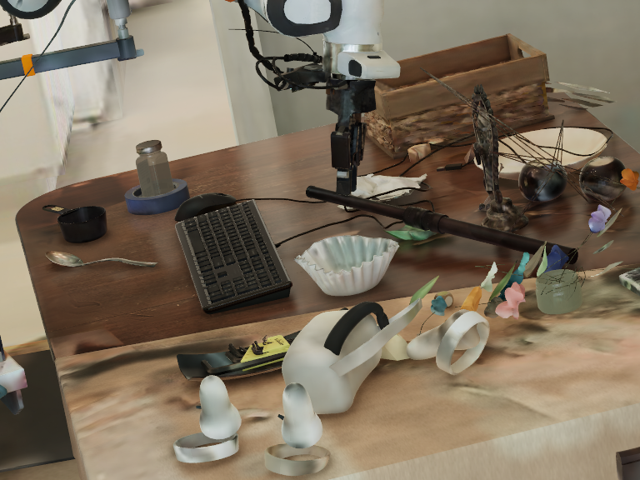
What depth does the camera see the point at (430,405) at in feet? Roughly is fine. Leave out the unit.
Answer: 11
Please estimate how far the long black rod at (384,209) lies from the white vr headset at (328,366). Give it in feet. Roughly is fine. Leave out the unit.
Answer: 2
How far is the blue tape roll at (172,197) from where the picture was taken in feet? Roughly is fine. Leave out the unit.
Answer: 14
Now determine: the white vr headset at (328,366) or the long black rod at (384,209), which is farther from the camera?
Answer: long black rod
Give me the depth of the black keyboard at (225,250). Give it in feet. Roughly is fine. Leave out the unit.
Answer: 13
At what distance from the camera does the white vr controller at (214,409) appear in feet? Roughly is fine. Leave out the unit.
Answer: 11
